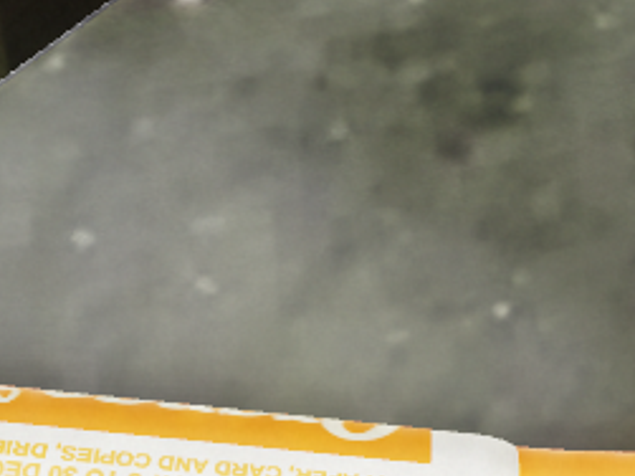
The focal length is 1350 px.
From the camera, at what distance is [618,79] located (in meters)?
0.216

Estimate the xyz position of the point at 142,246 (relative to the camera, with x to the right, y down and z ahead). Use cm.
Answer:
(-2.3, 0.1, 18.4)

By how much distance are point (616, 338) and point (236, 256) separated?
52 millimetres

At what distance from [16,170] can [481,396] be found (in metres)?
0.072

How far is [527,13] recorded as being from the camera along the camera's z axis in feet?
0.744

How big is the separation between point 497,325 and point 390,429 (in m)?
0.037

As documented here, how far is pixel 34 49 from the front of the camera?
63.9 centimetres

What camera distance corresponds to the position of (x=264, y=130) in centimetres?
20.2

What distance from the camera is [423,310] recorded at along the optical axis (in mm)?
180

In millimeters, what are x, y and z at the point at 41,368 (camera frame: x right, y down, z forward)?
(-33, 16, 170)

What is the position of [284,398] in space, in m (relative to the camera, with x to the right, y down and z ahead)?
(-0.004, 0.020, 0.168)

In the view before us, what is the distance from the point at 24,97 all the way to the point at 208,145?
0.091 ft

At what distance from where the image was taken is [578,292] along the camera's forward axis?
184mm

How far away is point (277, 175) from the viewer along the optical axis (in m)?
0.196

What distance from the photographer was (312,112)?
0.205m

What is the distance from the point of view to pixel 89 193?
7.51 inches
